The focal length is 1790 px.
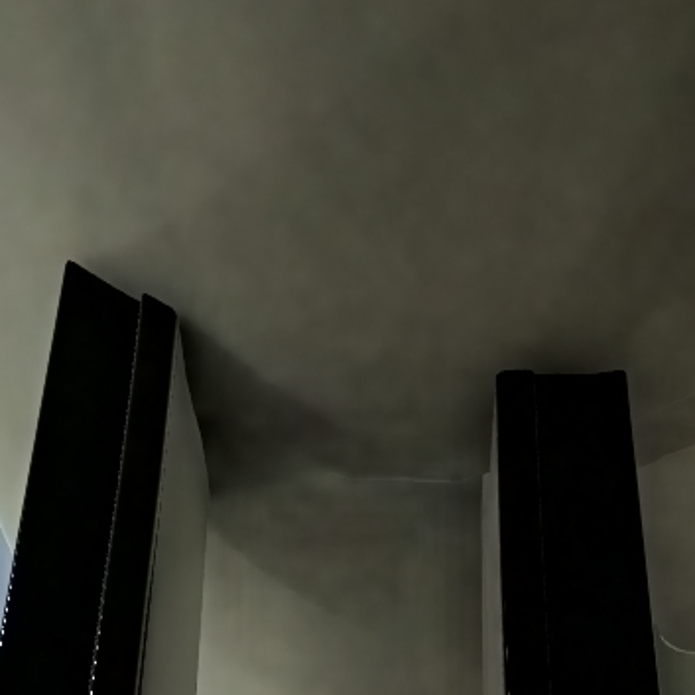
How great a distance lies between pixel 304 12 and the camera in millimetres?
82

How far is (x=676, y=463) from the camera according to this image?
115 millimetres

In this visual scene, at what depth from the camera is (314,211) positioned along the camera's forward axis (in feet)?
0.294

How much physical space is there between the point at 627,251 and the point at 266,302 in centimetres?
1.9

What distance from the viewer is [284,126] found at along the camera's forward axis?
0.285 feet

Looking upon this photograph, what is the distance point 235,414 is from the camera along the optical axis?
101 mm

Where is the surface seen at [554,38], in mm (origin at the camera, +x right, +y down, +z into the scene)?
(9, -14, 80)

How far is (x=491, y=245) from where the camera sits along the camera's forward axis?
0.089m

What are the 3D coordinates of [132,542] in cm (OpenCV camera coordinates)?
(-1.0, 0.9, 8.6)

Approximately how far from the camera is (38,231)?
10.2cm

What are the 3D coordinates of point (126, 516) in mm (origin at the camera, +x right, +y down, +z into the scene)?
(-11, 8, 87)

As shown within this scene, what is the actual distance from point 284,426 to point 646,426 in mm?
25

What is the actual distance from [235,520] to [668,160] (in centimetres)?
4.4

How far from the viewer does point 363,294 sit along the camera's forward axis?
92mm

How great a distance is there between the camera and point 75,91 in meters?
0.091

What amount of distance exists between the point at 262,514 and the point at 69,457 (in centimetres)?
2.5

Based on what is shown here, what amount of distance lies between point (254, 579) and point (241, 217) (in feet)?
0.116

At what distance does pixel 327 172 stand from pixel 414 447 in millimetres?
18
